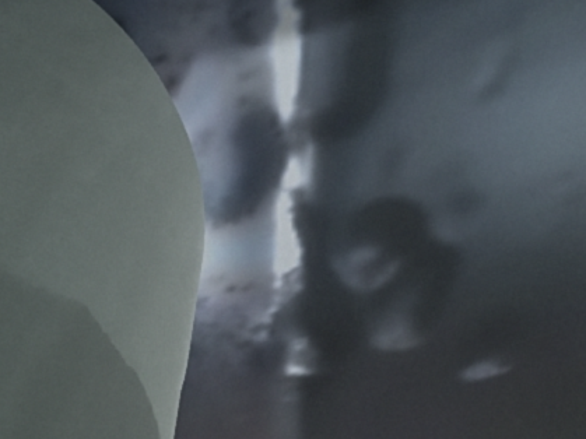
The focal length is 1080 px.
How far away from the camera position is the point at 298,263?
0.242 m

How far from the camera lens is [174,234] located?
128 millimetres

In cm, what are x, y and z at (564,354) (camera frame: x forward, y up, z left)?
(31.2, -3.8, -7.7)

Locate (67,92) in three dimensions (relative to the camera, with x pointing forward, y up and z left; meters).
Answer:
(0.117, 0.014, 0.025)

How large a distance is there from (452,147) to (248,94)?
5.5cm

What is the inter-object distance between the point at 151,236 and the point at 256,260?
0.118 metres

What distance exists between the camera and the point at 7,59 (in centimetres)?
11.2

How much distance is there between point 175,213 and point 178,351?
0.060 feet

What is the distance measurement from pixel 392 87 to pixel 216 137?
3.8cm

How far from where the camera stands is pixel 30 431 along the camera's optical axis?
7.7 centimetres

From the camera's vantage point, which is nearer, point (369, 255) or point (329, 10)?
point (329, 10)

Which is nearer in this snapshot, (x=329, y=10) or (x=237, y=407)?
(x=329, y=10)

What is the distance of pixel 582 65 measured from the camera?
237 millimetres

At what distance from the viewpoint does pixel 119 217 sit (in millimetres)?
111

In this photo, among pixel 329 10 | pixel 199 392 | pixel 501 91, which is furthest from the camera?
pixel 199 392

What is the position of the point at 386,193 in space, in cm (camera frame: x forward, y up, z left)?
(23.8, 0.6, -2.1)

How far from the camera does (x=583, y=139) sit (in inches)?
9.97

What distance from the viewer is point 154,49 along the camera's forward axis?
19.0cm

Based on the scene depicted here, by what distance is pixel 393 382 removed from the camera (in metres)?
0.287

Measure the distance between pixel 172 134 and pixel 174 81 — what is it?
5.7 cm

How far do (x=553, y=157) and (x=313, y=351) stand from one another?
7.3 cm

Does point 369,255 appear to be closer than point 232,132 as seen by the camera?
No

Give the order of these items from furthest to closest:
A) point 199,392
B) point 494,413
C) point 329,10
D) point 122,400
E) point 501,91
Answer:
point 494,413 > point 199,392 > point 501,91 > point 329,10 > point 122,400
